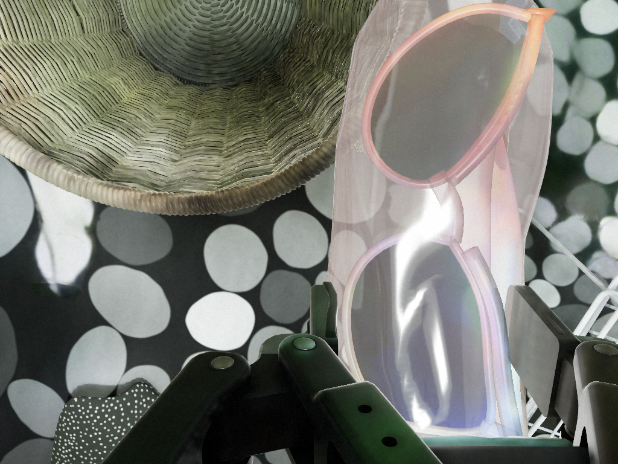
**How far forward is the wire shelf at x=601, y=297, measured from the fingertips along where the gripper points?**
25.2 cm

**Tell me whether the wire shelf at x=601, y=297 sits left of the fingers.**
no

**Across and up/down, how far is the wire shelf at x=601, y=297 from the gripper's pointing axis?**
20.3 cm right; 10.7 cm down

